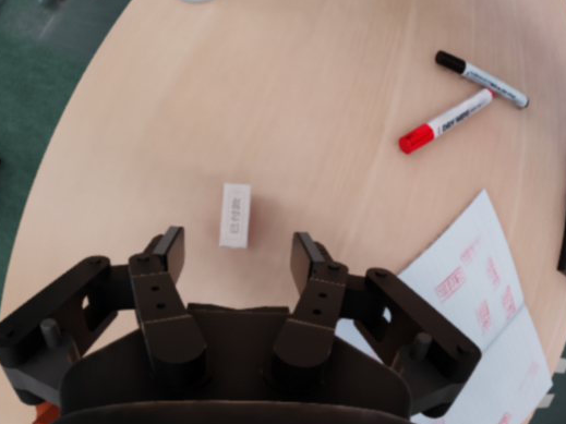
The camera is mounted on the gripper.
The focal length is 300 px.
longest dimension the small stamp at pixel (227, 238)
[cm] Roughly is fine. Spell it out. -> three centimetres
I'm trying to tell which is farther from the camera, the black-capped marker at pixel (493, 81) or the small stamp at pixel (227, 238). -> the black-capped marker
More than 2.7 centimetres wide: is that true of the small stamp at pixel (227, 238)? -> no
